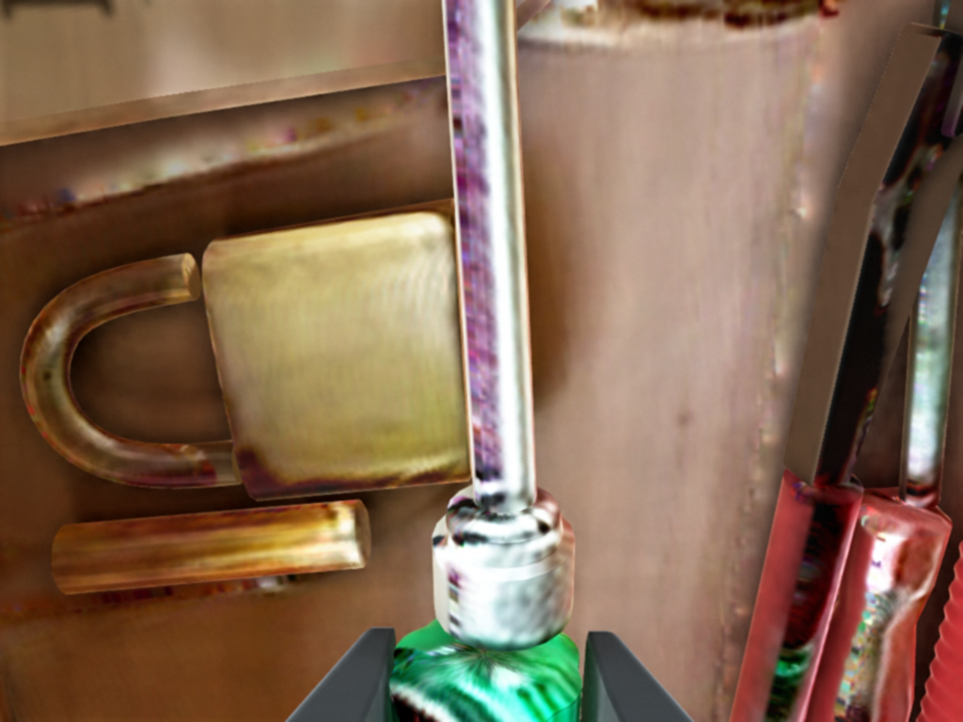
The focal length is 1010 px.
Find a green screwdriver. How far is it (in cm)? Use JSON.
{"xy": [513, 572], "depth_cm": 8.9}
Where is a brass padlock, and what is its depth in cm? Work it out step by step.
Pixel: (346, 358)
Opposite edges: (232, 235), (257, 501)
Size in the image = sqrt((257 - 232)**2 + (501 - 235)**2) = 267 px
Real size ~ 3.4 cm
Depth = focal length * real size / size in the image = 1010 * 3.4 / 267 = 12.9 cm
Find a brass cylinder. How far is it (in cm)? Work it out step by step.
Pixel: (297, 529)
Opposite edges: (50, 560), (370, 532)
Size in the image = sqrt((370 - 50)**2 + (560 - 532)**2) = 321 px
Real size ~ 4.5 cm
Depth = focal length * real size / size in the image = 1010 * 4.5 / 321 = 14.2 cm
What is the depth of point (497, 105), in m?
0.08
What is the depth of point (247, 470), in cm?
12.9
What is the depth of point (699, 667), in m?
0.16
